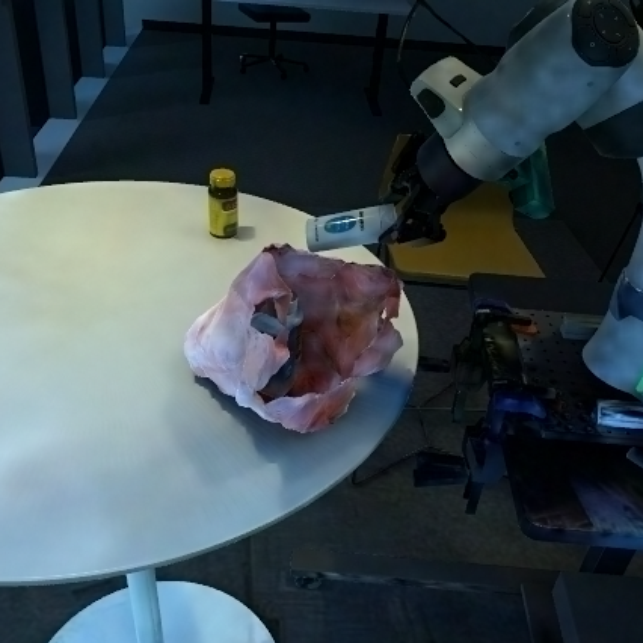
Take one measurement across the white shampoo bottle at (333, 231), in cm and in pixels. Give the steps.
Real size ~ 9.5 cm
Opposite edges: (306, 236), (381, 223)
Size in pixels = sqrt((381 - 306)**2 + (236 - 223)**2) = 76 px
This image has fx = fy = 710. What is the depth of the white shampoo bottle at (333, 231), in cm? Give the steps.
Depth = focal length * real size / size in pixels = 710 * 9.5 / 76 = 88.8 cm
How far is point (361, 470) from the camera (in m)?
2.281
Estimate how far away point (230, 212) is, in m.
1.166
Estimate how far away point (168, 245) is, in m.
1.170
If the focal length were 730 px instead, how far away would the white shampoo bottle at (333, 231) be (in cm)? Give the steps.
Depth = focal length * real size / size in pixels = 730 * 9.5 / 76 = 91.2 cm
